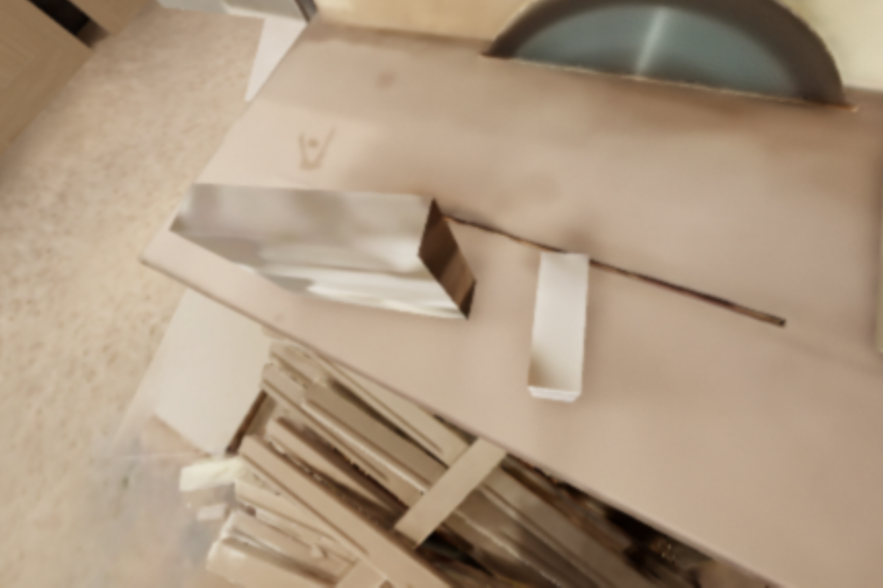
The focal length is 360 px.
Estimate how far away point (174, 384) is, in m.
1.205
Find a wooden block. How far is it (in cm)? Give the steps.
Position in the image: (326, 260)
Opposite edges: (173, 219), (466, 260)
Span in pixels = sqrt((466 - 173)^2 + (260 - 219)^2) = 296 px
True span ≈ 12.1 cm
Depth = focal length * true span / span in pixels = 360 * 12.1 / 296 = 14.7 cm
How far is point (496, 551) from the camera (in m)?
0.754
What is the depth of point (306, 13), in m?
0.353
